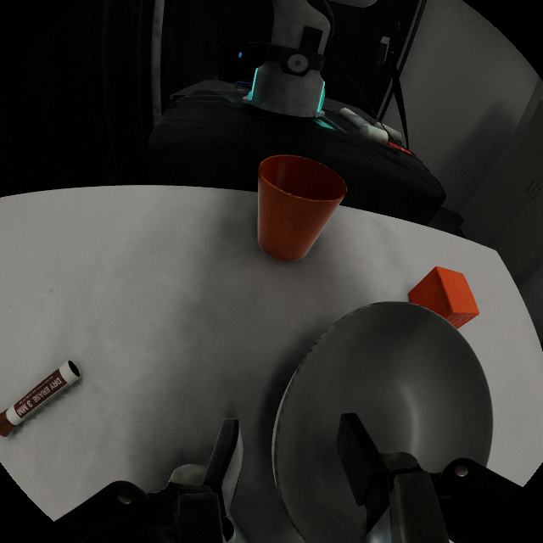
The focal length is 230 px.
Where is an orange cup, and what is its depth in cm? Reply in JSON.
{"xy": [282, 181], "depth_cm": 22.0}
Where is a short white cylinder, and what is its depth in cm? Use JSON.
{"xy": [379, 136], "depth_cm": 39.2}
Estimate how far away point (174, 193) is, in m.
0.269
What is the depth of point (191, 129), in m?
0.289
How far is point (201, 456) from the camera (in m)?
0.115
